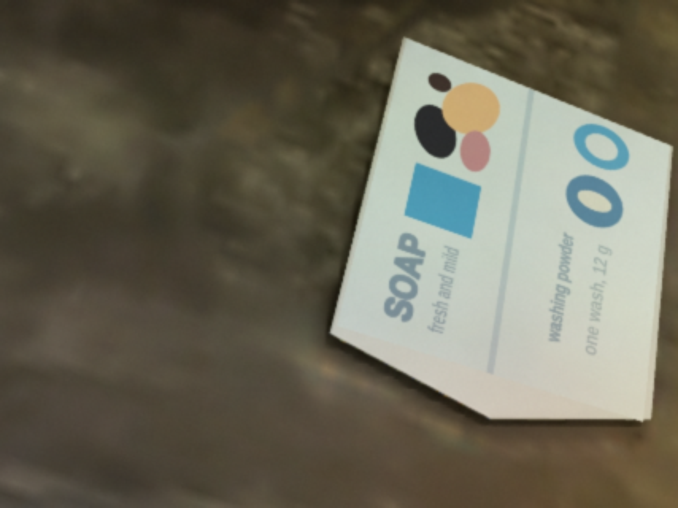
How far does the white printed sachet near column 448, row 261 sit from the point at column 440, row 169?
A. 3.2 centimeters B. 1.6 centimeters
A
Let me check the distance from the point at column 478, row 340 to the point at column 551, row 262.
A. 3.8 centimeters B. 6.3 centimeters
A
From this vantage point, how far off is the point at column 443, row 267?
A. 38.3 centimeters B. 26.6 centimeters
B
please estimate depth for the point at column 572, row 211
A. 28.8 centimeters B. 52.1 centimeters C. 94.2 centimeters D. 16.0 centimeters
A
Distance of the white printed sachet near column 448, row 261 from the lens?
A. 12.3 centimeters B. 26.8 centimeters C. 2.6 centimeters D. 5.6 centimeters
B
